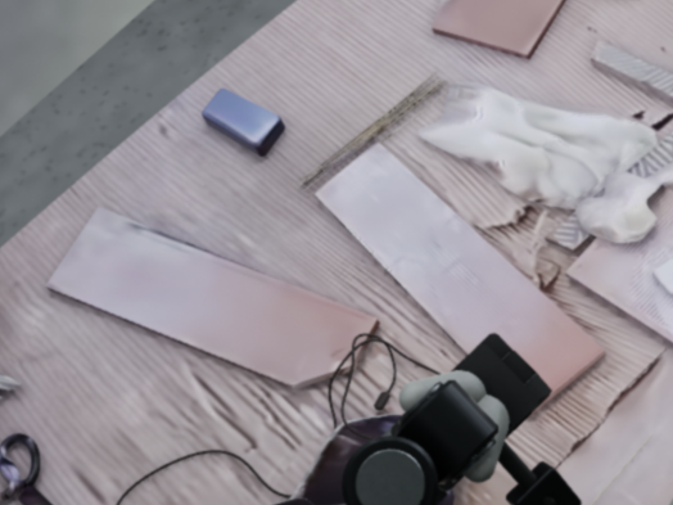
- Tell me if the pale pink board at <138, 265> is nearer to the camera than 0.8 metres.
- No
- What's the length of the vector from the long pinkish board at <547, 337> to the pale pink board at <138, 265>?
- Approx. 0.57 metres
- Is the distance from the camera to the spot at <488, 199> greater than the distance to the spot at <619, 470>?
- Yes
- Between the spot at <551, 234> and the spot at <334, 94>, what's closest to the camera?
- The spot at <551, 234>
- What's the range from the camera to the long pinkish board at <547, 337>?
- Approx. 1.64 metres
